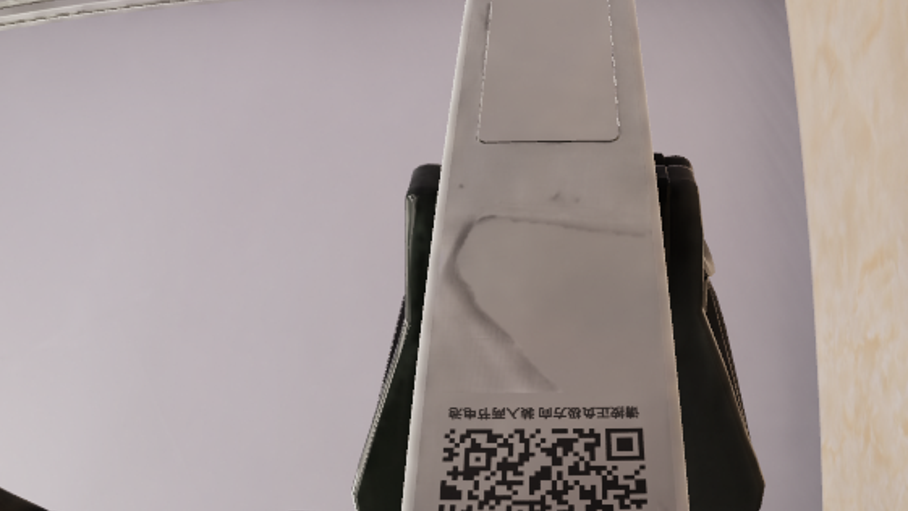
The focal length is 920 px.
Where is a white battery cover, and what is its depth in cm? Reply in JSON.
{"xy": [526, 75], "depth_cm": 16.4}
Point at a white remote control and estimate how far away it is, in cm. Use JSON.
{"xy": [528, 267], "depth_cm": 13.3}
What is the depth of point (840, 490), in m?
0.638
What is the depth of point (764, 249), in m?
0.788
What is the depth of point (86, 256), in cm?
79.9
